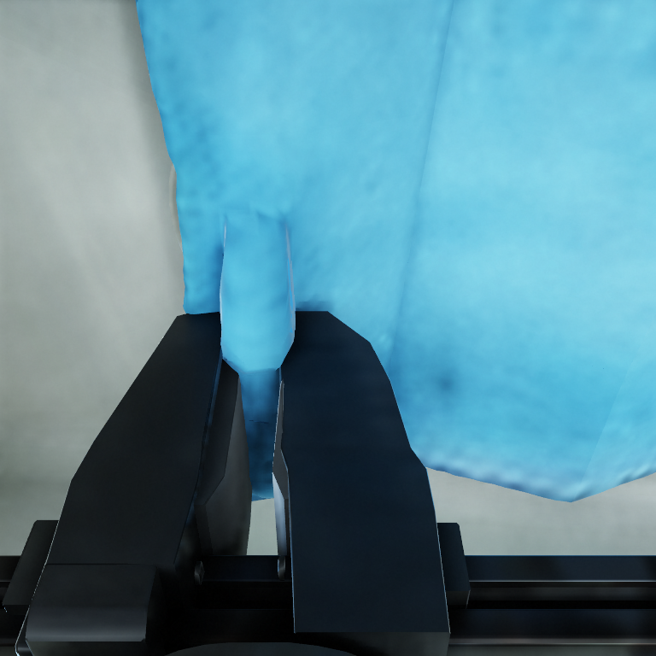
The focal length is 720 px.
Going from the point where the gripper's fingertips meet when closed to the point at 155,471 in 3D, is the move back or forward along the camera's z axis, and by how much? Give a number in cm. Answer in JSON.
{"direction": "back", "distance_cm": 3.5}

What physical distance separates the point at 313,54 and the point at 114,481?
0.180ft

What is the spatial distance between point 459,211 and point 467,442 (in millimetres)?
46

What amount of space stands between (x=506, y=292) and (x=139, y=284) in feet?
0.23

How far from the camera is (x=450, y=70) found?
0.322 feet

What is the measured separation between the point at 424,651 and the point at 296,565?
14 millimetres

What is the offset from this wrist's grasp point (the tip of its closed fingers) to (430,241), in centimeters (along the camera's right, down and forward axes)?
(2.5, -1.9, 0.1)

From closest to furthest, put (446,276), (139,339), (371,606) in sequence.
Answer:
(371,606) → (446,276) → (139,339)

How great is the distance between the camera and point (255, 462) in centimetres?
10.4

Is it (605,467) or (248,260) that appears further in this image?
(605,467)

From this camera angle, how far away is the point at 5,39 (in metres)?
0.11

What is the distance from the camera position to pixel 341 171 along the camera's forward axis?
0.10 m

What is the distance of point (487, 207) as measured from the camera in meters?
0.11

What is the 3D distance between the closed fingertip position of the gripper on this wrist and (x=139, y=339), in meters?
0.05

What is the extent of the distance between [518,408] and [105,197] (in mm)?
82

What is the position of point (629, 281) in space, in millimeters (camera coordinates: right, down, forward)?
(44, -7, 105)

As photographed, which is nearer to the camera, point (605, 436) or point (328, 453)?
point (328, 453)

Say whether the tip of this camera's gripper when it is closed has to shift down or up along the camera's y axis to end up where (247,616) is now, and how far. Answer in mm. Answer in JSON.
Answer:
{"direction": "down", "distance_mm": 24}

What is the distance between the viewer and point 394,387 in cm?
13.0

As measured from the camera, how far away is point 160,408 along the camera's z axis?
84mm

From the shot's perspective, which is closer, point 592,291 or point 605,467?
point 592,291

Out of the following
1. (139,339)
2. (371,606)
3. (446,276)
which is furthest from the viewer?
(139,339)

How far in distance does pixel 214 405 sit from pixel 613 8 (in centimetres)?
6.8

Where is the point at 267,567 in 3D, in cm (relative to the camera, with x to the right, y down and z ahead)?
(-0.7, 2.6, 7.8)

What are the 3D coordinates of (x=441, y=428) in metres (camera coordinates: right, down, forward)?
(0.021, 0.019, 0.133)

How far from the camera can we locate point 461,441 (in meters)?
0.13

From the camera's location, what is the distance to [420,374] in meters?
0.13
